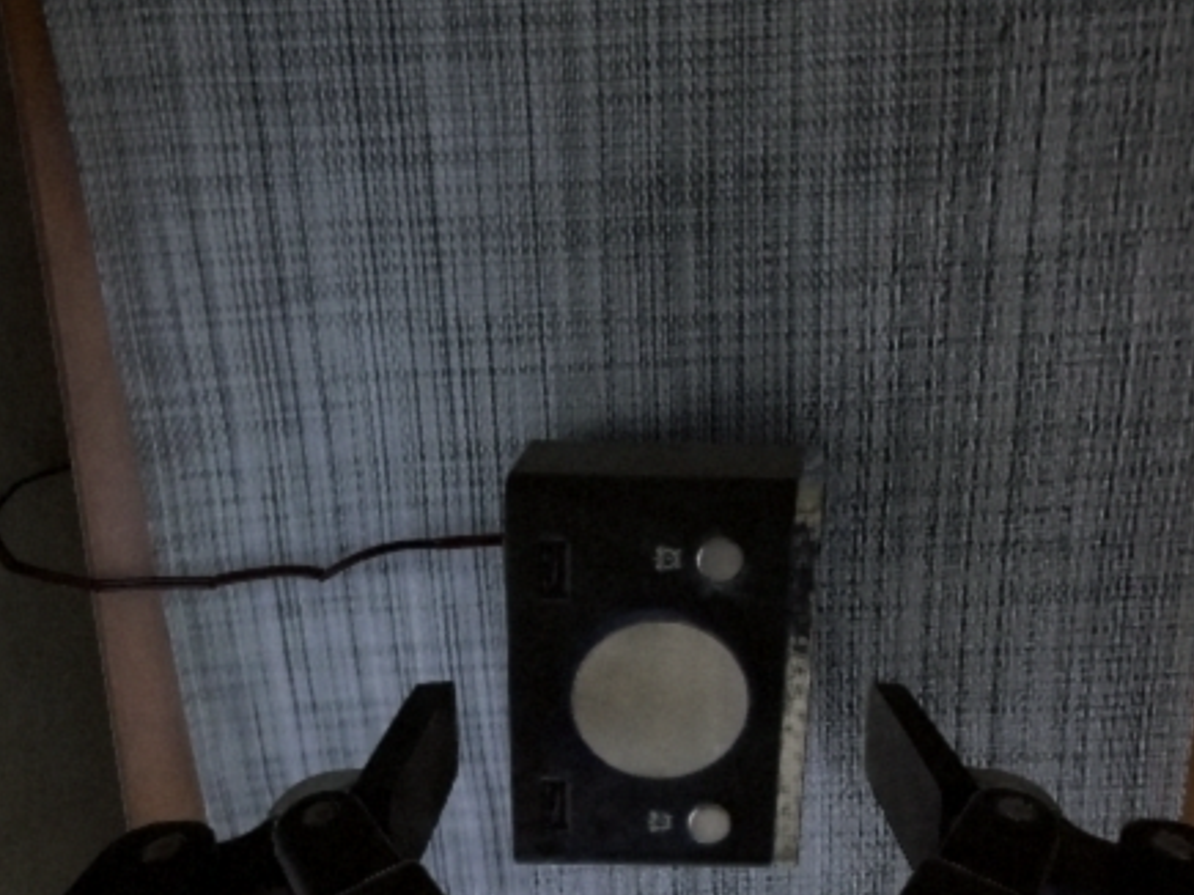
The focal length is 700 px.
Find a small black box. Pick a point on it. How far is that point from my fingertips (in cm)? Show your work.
Where the fingertips would meet: pixel (659, 693), depth: about 15.9 cm
Small black box: pixel (662, 643), depth: about 15.4 cm
Forward = object depth - fingertip depth = 15.4 - 15.9 = -0.5 cm
Right of the fingertips: about 0.1 cm
Down from the fingertips: about -1.2 cm
Distance = sqrt(forward^2 + right^2 + down^2) = sqrt((-0.5)^2 + 0.1^2 + (-1.2)^2) = 1.3 cm
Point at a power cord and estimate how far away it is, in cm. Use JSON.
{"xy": [97, 583], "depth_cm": 22.0}
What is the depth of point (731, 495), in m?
0.15
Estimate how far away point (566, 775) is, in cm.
16.4
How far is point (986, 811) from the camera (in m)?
0.10
